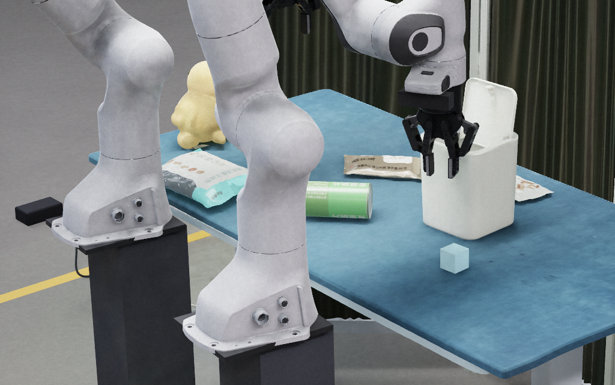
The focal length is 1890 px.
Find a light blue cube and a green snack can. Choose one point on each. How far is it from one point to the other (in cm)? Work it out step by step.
Light blue cube: at (454, 260), depth ≈ 323.3 cm
Green snack can: at (330, 192), depth ≈ 344.7 cm
Offset in the image plane ≈ 24.2 cm
Depth offset = 344.7 − 323.3 = 21.4 cm
Distance = √(offset in the image plane² + depth offset²) = √(24.2² + 21.4²) = 32.3 cm
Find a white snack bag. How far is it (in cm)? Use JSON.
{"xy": [521, 192], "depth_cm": 353.4}
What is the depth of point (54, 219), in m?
3.487
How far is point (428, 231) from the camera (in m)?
3.414
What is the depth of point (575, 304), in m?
3.120
